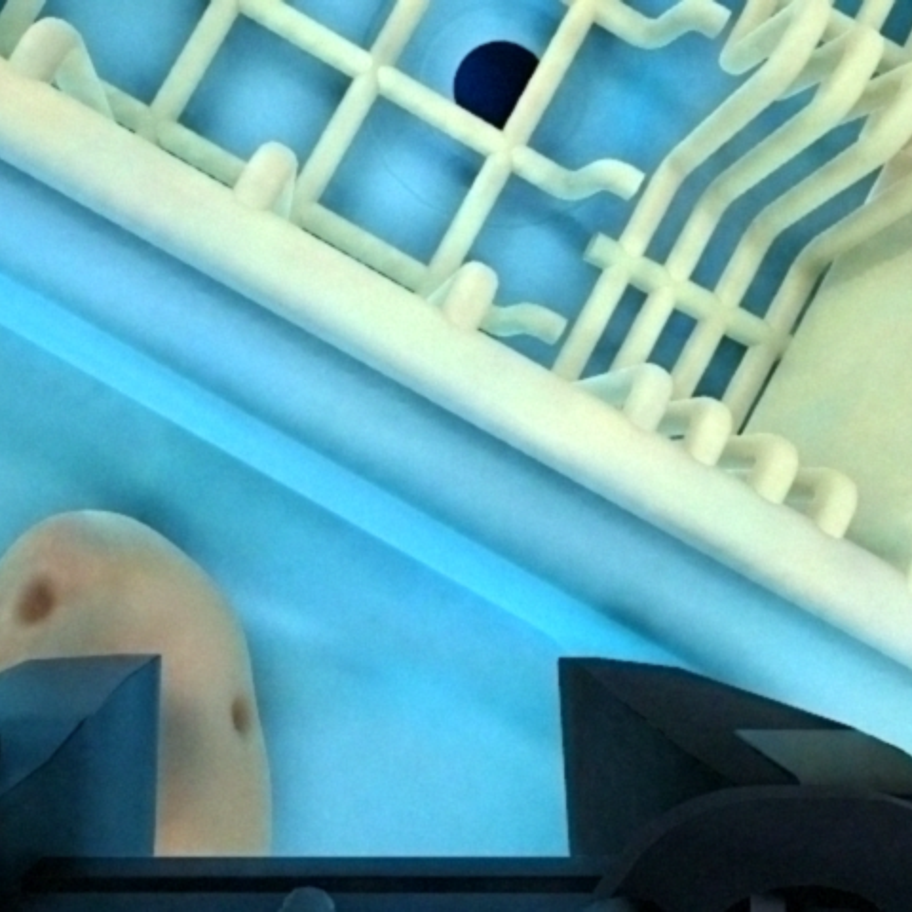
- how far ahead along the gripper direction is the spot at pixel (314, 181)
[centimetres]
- Approximately 4 centimetres.
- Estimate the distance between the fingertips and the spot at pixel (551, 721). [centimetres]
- Approximately 6 centimetres.
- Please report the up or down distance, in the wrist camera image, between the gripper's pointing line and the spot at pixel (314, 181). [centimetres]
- Up by 8 centimetres.
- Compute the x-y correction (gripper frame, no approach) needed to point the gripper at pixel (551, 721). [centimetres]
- Right by 3 centimetres / down by 1 centimetre.
